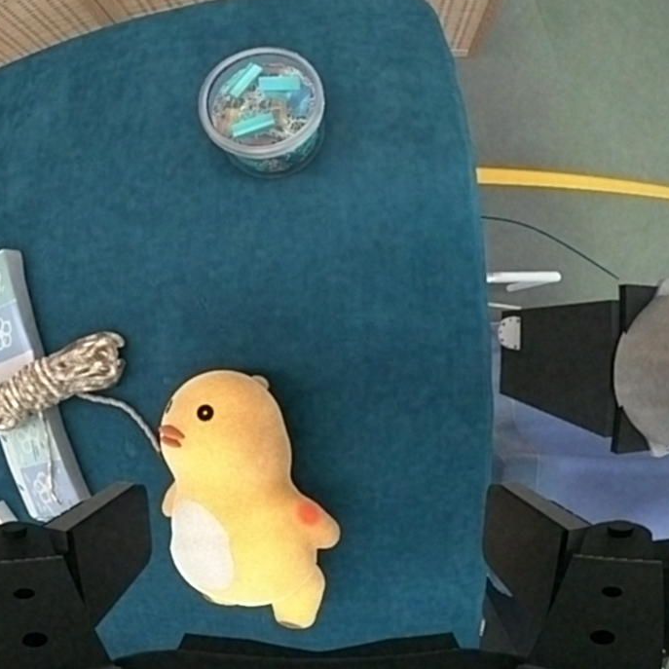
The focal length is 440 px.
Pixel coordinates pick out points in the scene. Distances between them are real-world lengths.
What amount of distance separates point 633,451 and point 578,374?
112 millimetres

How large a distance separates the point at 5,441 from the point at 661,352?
0.649m

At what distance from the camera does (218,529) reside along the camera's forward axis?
28.2 centimetres

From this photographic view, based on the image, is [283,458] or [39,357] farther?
[39,357]

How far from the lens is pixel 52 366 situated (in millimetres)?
347

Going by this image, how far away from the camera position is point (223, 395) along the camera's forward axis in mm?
307

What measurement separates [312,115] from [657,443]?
0.448m

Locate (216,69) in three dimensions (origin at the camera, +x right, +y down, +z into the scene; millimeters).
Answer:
(-96, -221, 311)

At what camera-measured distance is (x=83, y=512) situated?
7.1 centimetres

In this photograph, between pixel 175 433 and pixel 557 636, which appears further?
pixel 175 433

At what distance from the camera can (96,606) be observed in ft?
0.212

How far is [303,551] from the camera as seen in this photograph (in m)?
0.301

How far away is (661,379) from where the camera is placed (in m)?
0.312

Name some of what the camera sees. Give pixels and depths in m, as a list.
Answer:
- yellow plush toy [251, 494]: 0.297 m

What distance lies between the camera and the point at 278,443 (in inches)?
12.58

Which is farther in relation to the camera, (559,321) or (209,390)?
(559,321)

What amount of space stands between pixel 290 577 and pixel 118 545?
251mm

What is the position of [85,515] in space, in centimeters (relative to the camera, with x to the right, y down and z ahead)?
(-4.7, 3.5, 7.0)
